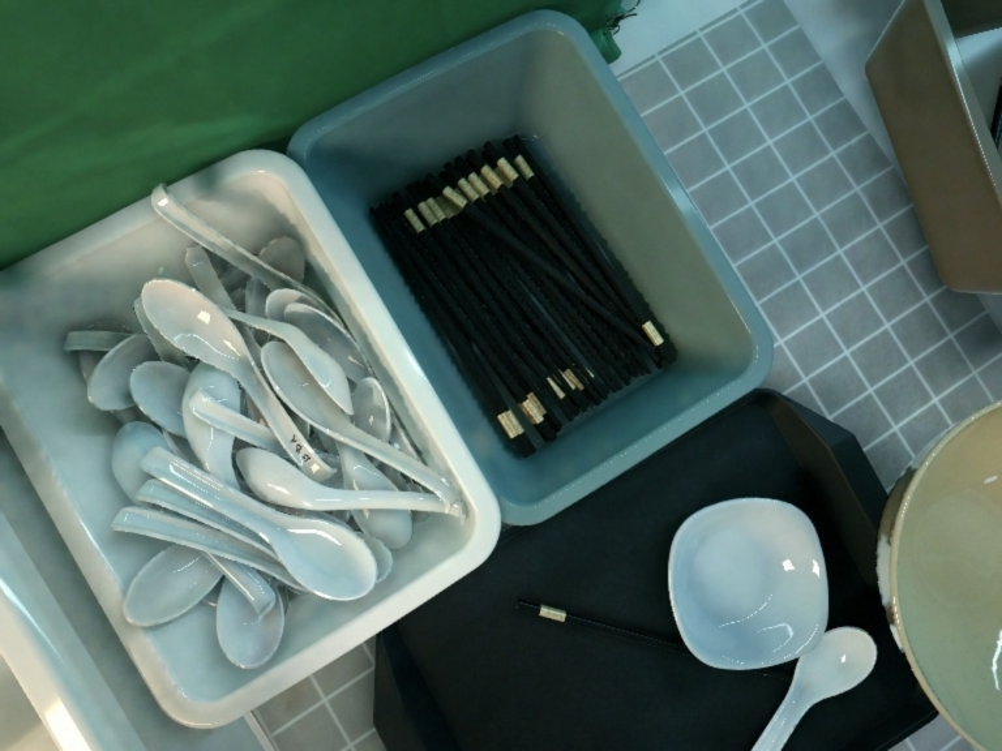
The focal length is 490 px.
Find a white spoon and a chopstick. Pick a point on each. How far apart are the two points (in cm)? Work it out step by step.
White spoon: at (847, 648), depth ≈ 38.8 cm
Chopstick: at (496, 347), depth ≈ 39.8 cm
Gap across the image ≈ 37.0 cm
Depth gap = 39.8 - 38.8 = 1.0 cm
Distance = sqrt(gap across the image^2 + depth gap^2) = sqrt(37.0^2 + 1.0^2) = 37.0 cm
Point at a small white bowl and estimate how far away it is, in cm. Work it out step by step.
Pixel: (767, 570)
Opposite edges: (733, 499), (761, 667)
Size in pixels = sqrt((761 - 733)^2 + (667 - 499)^2) = 170 px
Real size ≈ 12.8 cm
Depth = focal length * real size / size in pixels = 490 * 12.8 / 170 = 36.9 cm
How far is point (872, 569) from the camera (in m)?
0.41
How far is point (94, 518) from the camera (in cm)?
29.7
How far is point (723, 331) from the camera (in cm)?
35.4
